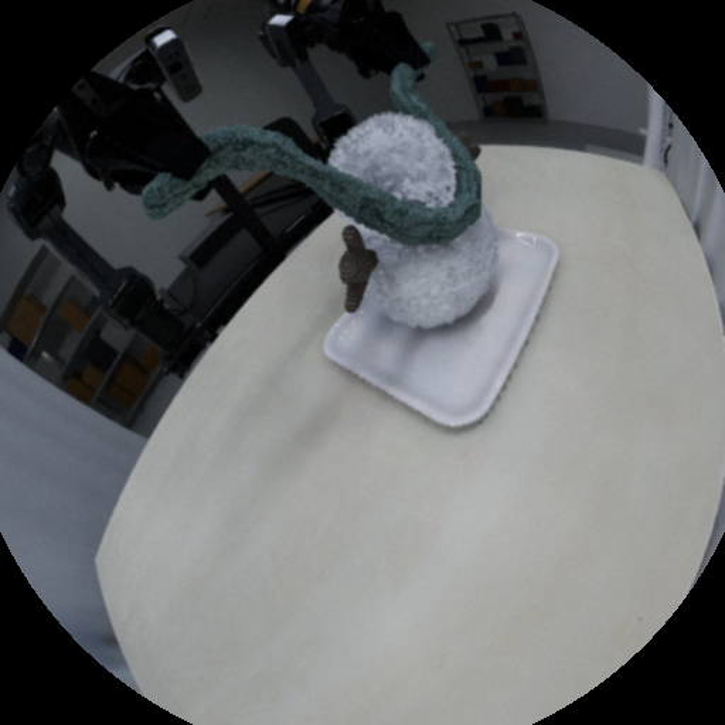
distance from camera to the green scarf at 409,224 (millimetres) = 158
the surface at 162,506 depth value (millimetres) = 300
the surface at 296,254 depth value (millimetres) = 509
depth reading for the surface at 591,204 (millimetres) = 269
